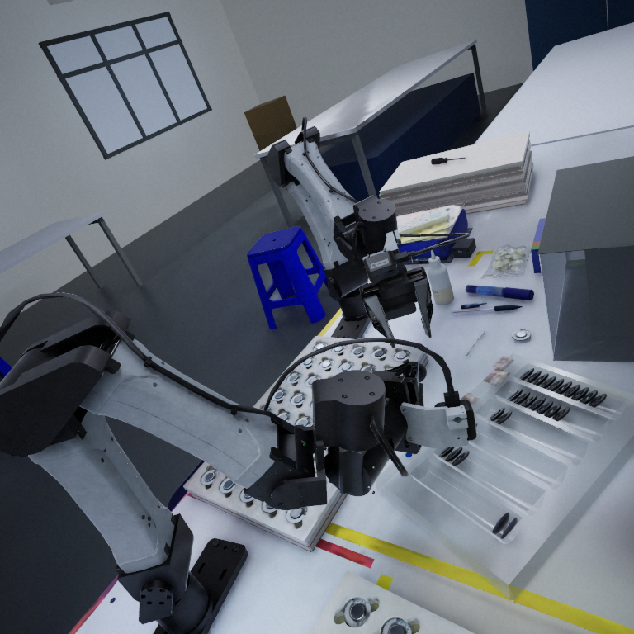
Q1. By what amount is the blue stool seen at (x=276, y=257) deeper than the clear bag seen at (x=515, y=266) (centimetres)?
A1. 154.3 centimeters

Q2. Say the depth of pixel (x=305, y=523). Measure in centimetres.
A2. 63.7 centimeters

Q3. Give me the range from the camera to pixel (x=59, y=389). Measure in centimetres.
A3. 37.9 centimeters

Q4. Looking at this photo, what's the depth of pixel (x=351, y=550) (centimetres)?
A4. 61.7 centimeters

